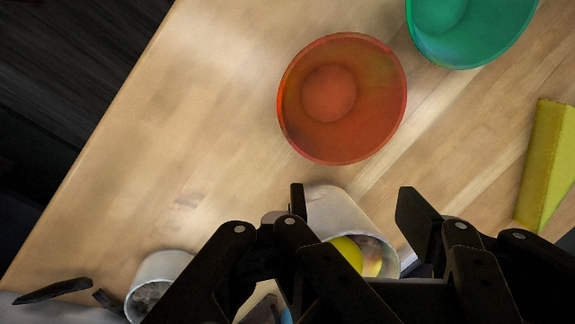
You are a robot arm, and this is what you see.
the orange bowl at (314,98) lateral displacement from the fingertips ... left 0.3cm
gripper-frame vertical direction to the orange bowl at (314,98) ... up
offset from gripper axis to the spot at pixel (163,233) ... left 18.2cm, down 13.1cm
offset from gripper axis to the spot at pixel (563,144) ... right 28.1cm, down 2.4cm
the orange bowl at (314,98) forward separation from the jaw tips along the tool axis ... 18.2cm
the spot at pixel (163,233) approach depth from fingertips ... 17.1cm
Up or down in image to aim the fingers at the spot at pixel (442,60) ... up
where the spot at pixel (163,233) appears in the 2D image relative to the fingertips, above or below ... below
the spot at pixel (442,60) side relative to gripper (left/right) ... right
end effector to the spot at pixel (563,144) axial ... 18.4cm
